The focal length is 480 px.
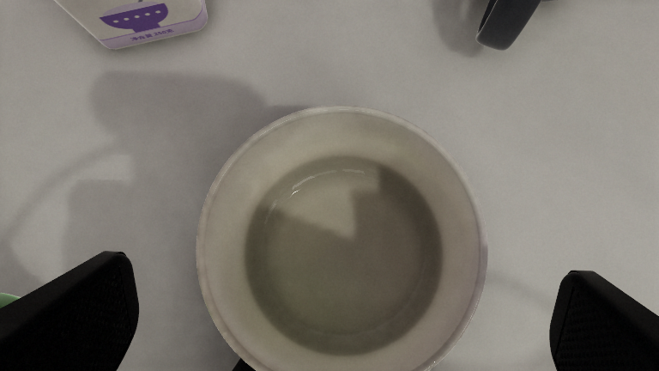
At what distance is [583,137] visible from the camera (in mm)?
229

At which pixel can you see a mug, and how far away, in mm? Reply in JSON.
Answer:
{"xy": [314, 247], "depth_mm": 220}

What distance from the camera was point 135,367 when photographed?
0.719 feet

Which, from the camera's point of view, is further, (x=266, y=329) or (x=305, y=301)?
(x=305, y=301)

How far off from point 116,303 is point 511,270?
0.564ft

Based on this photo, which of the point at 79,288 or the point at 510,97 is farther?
the point at 510,97

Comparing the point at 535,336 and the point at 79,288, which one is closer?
the point at 79,288

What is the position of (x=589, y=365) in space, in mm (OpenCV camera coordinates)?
(52, 36, 98)

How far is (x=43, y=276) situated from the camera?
0.747 feet

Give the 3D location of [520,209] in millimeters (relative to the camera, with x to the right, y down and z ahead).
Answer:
(89, 11, 225)

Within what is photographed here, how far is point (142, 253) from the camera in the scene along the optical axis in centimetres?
22.8

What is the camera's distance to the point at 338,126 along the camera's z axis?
160 millimetres

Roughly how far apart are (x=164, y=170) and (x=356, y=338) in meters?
0.120

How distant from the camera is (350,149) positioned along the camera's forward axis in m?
0.200

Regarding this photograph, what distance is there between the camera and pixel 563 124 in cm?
23.1

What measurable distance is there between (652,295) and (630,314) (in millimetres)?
157

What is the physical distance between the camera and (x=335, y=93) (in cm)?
23.8

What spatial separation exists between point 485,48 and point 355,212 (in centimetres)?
10.4
